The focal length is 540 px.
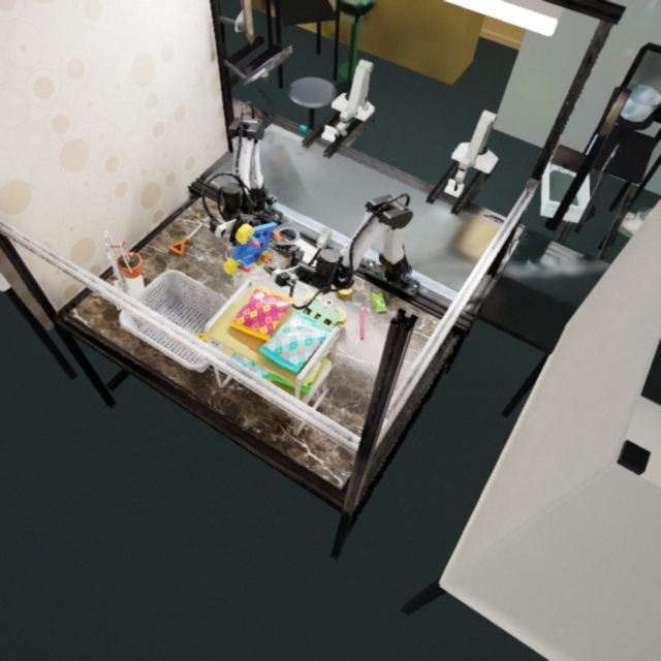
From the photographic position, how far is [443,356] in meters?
1.869

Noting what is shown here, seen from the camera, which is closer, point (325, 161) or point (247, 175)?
point (247, 175)

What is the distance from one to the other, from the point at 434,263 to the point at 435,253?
0.053 metres

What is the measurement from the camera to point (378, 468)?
5.369 ft

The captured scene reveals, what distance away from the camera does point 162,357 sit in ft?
5.764

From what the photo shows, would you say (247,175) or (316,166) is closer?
(247,175)

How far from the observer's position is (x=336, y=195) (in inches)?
86.83

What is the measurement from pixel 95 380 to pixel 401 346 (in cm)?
184.5

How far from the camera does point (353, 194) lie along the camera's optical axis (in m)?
2.214

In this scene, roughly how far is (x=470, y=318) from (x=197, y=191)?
1195 millimetres

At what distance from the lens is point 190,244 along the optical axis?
79.86 inches

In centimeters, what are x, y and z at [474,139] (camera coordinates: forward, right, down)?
(214.6, 57.6, -76.2)

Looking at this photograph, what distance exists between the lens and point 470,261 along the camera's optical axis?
6.707 feet

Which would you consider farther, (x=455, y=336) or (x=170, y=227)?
(x=170, y=227)

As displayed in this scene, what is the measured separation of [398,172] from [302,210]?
47.5cm

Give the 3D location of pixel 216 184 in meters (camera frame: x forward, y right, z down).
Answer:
(2.207, -0.469, -0.601)

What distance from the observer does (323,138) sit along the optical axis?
7.895 ft

